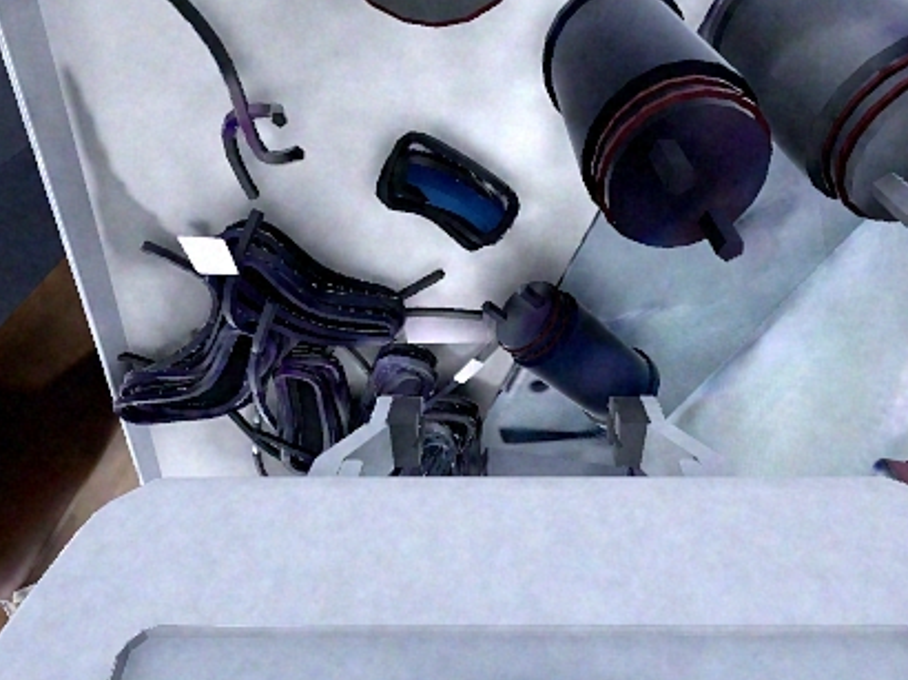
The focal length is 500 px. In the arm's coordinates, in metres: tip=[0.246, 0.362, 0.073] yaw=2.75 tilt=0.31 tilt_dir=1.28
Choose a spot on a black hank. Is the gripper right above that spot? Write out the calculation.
Black hank: at (275, 275)
Spot straight below the gripper: (505, 265)
Gap right in the picture ~ -0.095 m
Gap up in the picture ~ 0.017 m
Picture right, in the arm's axes = (cos(yaw), sin(yaw)) = (cos(2.75), sin(2.75)) = (-0.924, 0.382)
Picture up, in the arm's axes = (-sin(yaw), cos(yaw)) = (-0.382, -0.924)
Move = gap right * picture right + gap up * picture up = -0.095 * (-0.924, 0.382) + 0.017 * (-0.382, -0.924) = (0.081, -0.052) m
New position = tip + move = (0.246, 0.362) + (0.081, -0.052) = (0.327, 0.310) m
Length of the move = sqrt(0.081**2 + (-0.052)**2) = 0.096 m
Lined up (within 0.02 m)? 0.096 >= 0.02, so no
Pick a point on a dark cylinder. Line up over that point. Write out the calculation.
Dark cylinder: at (585, 357)
Spot straight below the gripper: (505, 265)
Gap right in the picture ~ 0.034 m
Gap up in the picture ~ -0.023 m
Picture right, in the arm's axes = (cos(yaw), sin(yaw)) = (cos(2.75), sin(2.75)) = (-0.924, 0.382)
Picture up, in the arm's axes = (-sin(yaw), cos(yaw)) = (-0.382, -0.924)
Move = gap right * picture right + gap up * picture up = 0.034 * (-0.924, 0.382) + (-0.023) * (-0.382, -0.924) = (-0.023, 0.034) m
New position = tip + move = (0.246, 0.362) + (-0.023, 0.034) = (0.223, 0.396) m
Length of the move = sqrt((-0.023)**2 + 0.034**2) = 0.041 m
Lined up before moving (within 0.02 m)? 0.041 >= 0.02, so no
